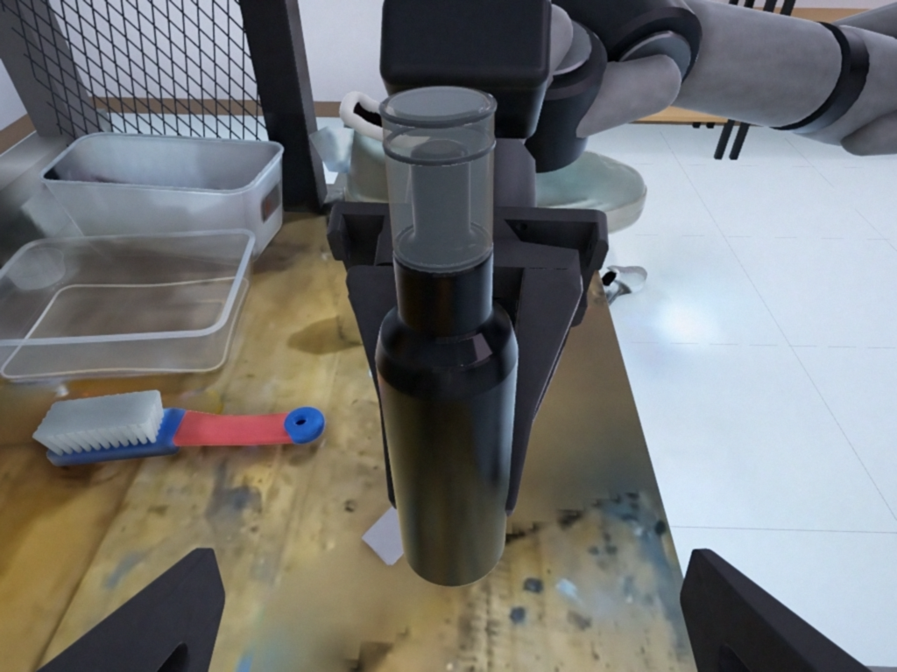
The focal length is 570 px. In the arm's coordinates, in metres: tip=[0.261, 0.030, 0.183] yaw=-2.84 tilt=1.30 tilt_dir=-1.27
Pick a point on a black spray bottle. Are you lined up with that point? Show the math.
Black spray bottle: at (439, 491)
Going straight down, the gripper lands: below the picture
Error right in the picture ≈ -0.003 m
Error up in the picture ≈ 0.038 m
Picture right, in the arm's axes = (cos(yaw), sin(yaw)) = (cos(-2.84), sin(-2.84)) = (-0.955, -0.297)
Picture up, in the arm's axes = (-sin(yaw), cos(yaw)) = (0.297, -0.955)
Move = error right × picture right + error up × picture up = -0.003 × (-0.955, -0.297) + 0.038 × (0.297, -0.955) = (0.014, -0.035) m
Goal = tip + move = (0.261, 0.030) + (0.014, -0.035) = (0.275, -0.005) m
Length of the move = √(0.014² + (-0.035)²) = 0.038 m
Lined up (within 0.02 m)? 0.038 ≥ 0.02, so no
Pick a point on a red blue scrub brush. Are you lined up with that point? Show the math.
Red blue scrub brush: at (72, 441)
Going straight down, the gripper lands: below the picture
Error right in the picture ≈ -0.210 m
Error up in the picture ≈ 0.145 m
Picture right, in the arm's axes = (cos(yaw), sin(yaw)) = (cos(-2.84), sin(-2.84)) = (-0.955, -0.297)
Picture up, in the arm's axes = (-sin(yaw), cos(yaw)) = (0.297, -0.955)
Move = error right × picture right + error up × picture up = -0.210 × (-0.955, -0.297) + 0.145 × (0.297, -0.955) = (0.244, -0.076) m
Goal = tip + move = (0.261, 0.030) + (0.244, -0.076) = (0.505, -0.046) m
Length of the move = √(0.244² + (-0.076)²) = 0.256 m
Lined up (within 0.02 m)? 0.256 ≥ 0.02, so no
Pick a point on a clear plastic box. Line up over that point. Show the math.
Clear plastic box: at (106, 322)
Going straight down, the gripper lands: below the picture
Error right in the picture ≈ -0.256 m
Error up in the picture ≈ 0.271 m
Picture right, in the arm's axes = (cos(yaw), sin(yaw)) = (cos(-2.84), sin(-2.84)) = (-0.955, -0.297)
Picture up, in the arm's axes = (-sin(yaw), cos(yaw)) = (0.297, -0.955)
Move = error right × picture right + error up × picture up = -0.256 × (-0.955, -0.297) + 0.271 × (0.297, -0.955) = (0.325, -0.183) m
Goal = tip + move = (0.261, 0.030) + (0.325, -0.183) = (0.586, -0.153) m
Length of the move = √(0.325² + (-0.183)²) = 0.373 m
Lined up to begin with (within 0.02 m)? 0.373 ≥ 0.02, so no
